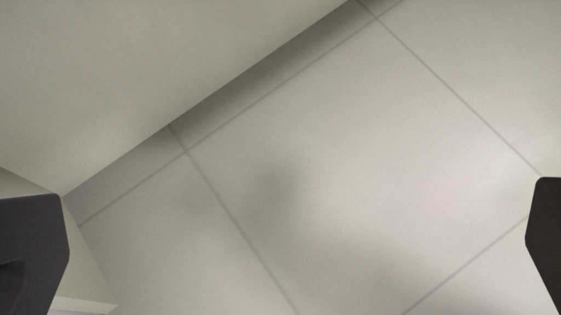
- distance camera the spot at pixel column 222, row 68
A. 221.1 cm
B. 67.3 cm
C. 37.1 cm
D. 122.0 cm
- D. 122.0 cm
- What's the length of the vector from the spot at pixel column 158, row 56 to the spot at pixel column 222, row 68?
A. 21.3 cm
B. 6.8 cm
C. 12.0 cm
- A. 21.3 cm
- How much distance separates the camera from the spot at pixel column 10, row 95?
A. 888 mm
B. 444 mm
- A. 888 mm
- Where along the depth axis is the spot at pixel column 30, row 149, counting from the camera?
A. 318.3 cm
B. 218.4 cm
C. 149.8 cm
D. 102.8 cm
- D. 102.8 cm
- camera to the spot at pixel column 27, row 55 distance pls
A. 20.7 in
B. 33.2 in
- B. 33.2 in
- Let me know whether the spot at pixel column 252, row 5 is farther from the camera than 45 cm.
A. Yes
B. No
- A. Yes
